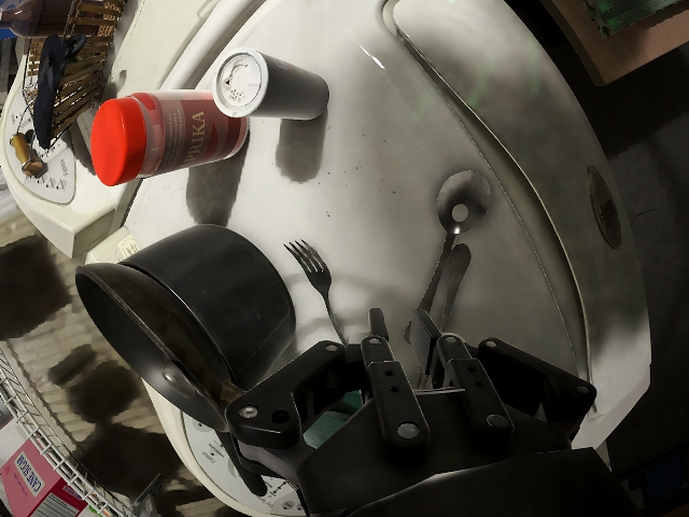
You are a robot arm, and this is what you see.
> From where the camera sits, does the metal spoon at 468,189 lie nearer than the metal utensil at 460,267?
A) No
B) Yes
B)
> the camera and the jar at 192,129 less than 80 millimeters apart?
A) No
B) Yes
A)
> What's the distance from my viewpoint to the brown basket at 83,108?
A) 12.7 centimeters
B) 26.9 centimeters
B)
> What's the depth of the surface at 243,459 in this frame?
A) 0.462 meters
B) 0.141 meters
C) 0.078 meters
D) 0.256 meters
C)
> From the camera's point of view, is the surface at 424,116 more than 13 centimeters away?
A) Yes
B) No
A)
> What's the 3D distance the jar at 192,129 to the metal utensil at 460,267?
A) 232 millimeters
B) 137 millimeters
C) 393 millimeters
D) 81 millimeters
A)
